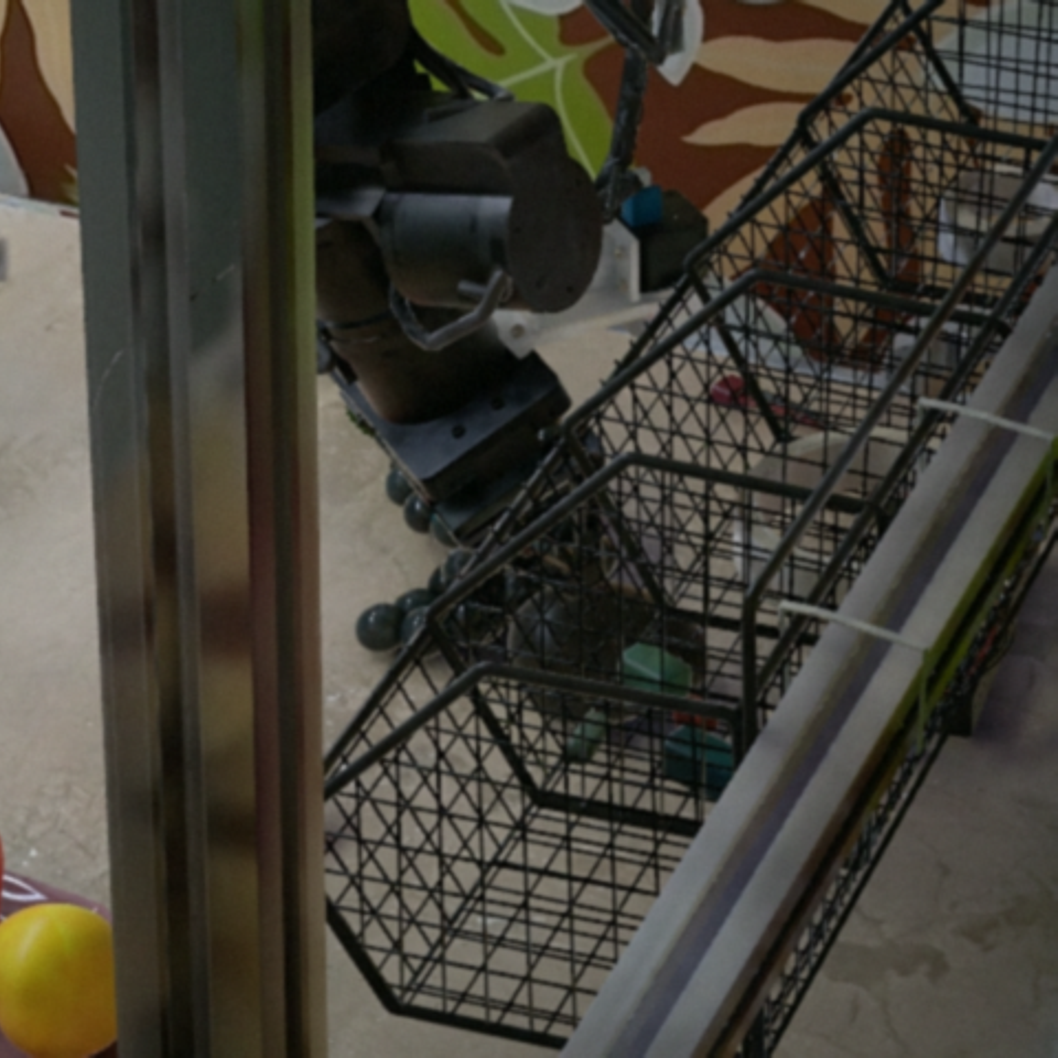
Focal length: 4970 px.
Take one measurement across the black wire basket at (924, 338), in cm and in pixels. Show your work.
Real size: about 15.2 cm
Edge pixels: (564, 420), (991, 657)
Size in pixels = sqrt((991 - 564)^2 + (657 - 420)^2) = 488 px
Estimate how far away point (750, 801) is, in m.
1.28
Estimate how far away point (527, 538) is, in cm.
143.9
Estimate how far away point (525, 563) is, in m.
1.89
